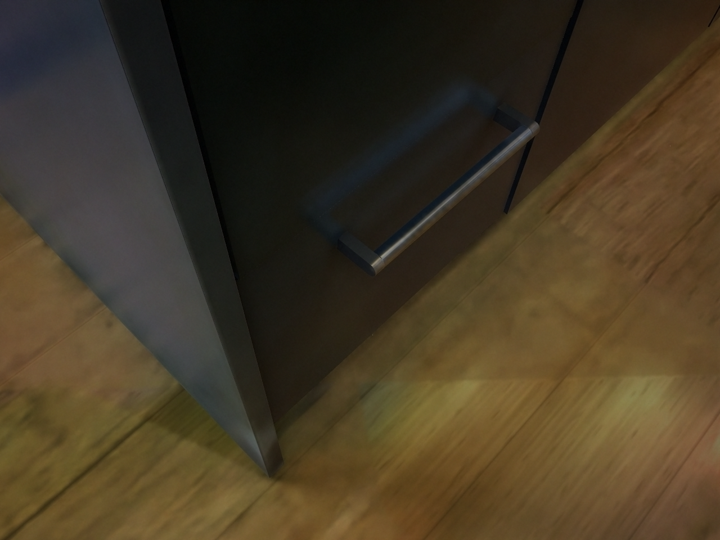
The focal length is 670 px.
What's the range from the camera to the spot at (637, 468)? [inches] Just the number.
25.7
Any idea how far the spot at (701, 438) is from the spot at (334, 345)? [inches] Just the number.
15.6
Which one is more in the foreground, the spot at (458, 157) or the spot at (90, 67)?
spot at (90, 67)
Measure how far the spot at (637, 468) and the spot at (458, 157) are from each other. [inches] Just the number.
14.8
